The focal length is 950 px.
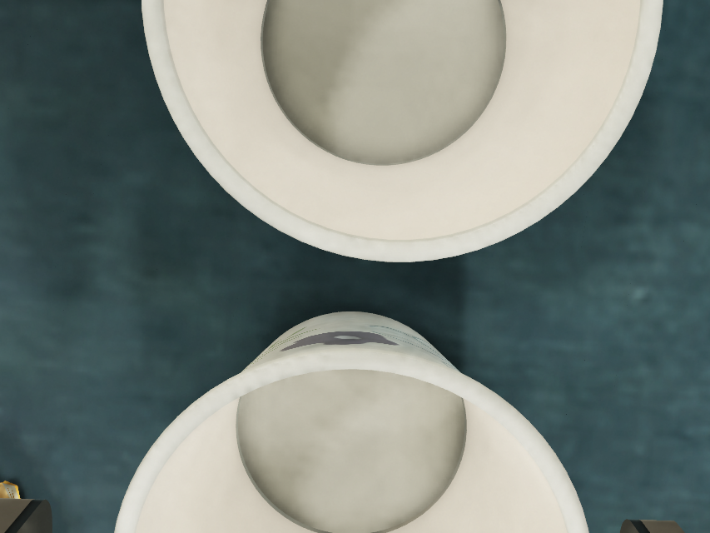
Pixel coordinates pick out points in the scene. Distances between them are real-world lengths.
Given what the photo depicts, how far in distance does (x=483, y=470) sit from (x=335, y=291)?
0.052m

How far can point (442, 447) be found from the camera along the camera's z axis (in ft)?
0.723

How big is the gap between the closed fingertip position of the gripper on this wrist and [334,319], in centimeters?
6.3

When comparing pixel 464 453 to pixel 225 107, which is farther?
pixel 464 453

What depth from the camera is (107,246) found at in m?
0.218

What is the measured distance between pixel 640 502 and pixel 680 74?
0.100 meters

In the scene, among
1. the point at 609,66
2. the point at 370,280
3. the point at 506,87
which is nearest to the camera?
the point at 609,66

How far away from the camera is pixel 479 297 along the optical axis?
0.723 feet

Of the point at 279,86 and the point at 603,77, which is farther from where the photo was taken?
the point at 279,86

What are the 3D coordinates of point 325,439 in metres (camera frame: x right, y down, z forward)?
(-0.007, 0.040, 0.220)

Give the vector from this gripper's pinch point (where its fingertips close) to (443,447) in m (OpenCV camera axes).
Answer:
(0.024, -0.003, 0.071)

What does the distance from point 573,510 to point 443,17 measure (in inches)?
4.39

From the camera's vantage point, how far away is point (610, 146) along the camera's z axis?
0.133 metres

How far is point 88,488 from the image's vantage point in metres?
0.227

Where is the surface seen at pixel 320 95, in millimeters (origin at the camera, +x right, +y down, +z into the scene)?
(-8, -38, 208)

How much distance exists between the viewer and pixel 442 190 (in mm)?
171

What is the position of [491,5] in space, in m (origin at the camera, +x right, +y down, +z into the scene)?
(0.029, -0.056, 0.206)

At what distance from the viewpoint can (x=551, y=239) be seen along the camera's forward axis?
0.218 m

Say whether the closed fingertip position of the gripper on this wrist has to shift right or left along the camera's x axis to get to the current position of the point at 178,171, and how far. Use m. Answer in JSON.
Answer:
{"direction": "left", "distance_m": 0.037}

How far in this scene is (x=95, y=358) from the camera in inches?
8.75

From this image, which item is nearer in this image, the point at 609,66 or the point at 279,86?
the point at 609,66

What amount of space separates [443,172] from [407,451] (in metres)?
0.071

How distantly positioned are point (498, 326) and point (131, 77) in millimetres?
101

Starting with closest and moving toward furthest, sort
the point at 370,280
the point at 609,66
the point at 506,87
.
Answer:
the point at 609,66, the point at 506,87, the point at 370,280

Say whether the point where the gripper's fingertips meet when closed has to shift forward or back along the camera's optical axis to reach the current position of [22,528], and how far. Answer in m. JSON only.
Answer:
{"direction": "back", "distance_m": 0.020}

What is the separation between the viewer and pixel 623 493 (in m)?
0.227

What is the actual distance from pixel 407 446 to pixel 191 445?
6.3 cm
